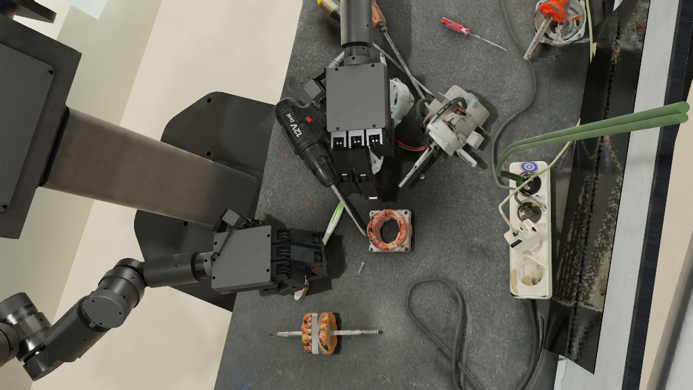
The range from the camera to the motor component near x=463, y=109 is 112.5 centimeters.
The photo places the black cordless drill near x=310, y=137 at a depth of 126.4 centimeters.
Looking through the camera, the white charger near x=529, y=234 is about 101.7 centimeters away.
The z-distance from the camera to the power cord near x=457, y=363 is 113.4 centimeters.
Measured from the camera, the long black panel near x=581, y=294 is 94.6 centimeters away.
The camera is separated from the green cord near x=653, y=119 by 35.7 centimeters.
